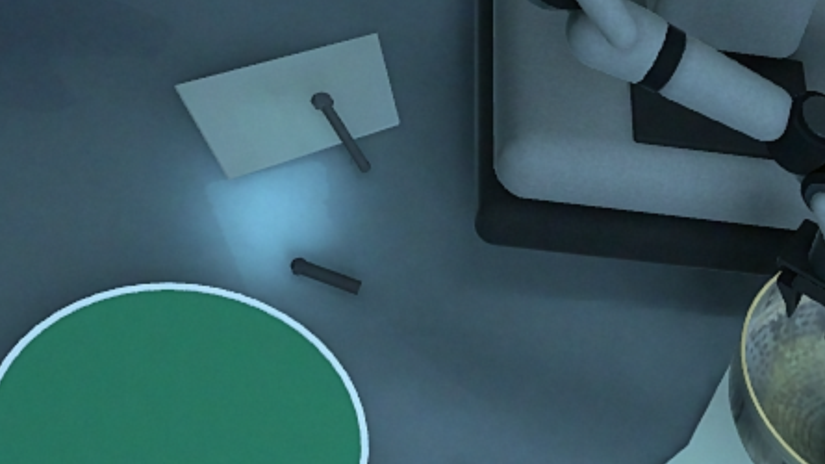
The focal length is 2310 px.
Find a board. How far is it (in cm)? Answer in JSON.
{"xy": [254, 138], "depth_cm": 256.3}
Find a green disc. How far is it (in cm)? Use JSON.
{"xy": [190, 431], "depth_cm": 227.1}
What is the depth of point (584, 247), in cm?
247.4
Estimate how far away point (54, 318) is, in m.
2.316
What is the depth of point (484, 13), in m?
2.629
